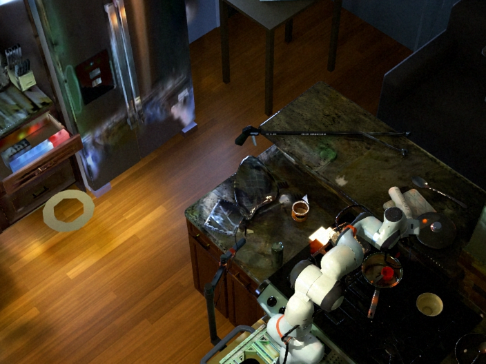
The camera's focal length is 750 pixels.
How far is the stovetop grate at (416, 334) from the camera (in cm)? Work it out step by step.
True size ≈ 22.7 cm
Opposite edges: (393, 310), (430, 349)
Size in the image = √((430 - 393)² + (349 - 310)²) = 54 px
Distance from the camera = focal length × true size / size in the image = 750 × 22.7 / 54 = 315.3 cm
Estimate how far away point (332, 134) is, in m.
3.76
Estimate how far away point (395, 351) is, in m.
3.19
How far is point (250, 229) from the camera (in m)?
3.64
